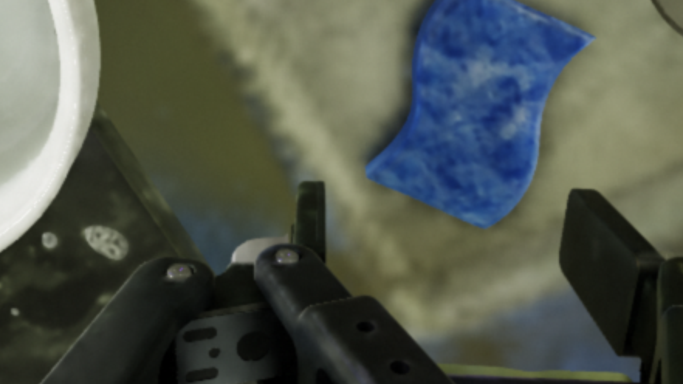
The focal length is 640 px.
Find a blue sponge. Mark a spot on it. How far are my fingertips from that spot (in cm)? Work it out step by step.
Where the fingertips would meet: at (439, 212), depth ≈ 16.7 cm
Blue sponge: at (440, 146), depth ≈ 32.1 cm
Ahead = object depth - fingertip depth = 32.1 - 16.7 = 15.4 cm
Right of the fingertips ≈ 3.4 cm
Down from the fingertips ≈ -0.8 cm
Straight-line distance = √(ahead² + right² + down²) = √(15.4² + 3.4² + (-0.8)²) = 15.8 cm
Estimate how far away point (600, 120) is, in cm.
33.2
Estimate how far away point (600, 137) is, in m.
0.333
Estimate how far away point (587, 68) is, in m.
0.327
